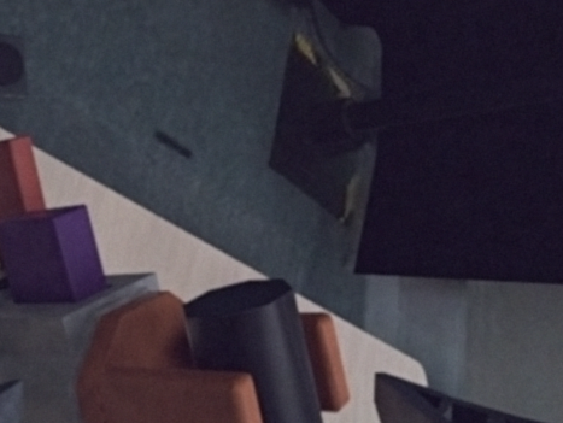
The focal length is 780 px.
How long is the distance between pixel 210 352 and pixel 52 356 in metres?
0.043

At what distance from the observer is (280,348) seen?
15.9 centimetres

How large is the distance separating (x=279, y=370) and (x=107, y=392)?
0.037m

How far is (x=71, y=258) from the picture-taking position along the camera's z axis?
187mm

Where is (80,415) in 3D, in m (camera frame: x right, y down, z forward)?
(-0.044, 0.044, 0.174)

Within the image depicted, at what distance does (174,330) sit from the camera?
0.621 feet

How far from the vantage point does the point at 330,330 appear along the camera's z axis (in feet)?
0.578

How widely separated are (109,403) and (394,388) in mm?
78

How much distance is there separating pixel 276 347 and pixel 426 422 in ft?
0.209

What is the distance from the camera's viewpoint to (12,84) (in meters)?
1.010

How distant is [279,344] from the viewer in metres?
0.159

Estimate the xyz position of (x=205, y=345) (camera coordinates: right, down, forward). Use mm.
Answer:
(-15, 26, 160)

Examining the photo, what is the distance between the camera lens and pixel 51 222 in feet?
0.602

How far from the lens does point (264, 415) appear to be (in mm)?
160
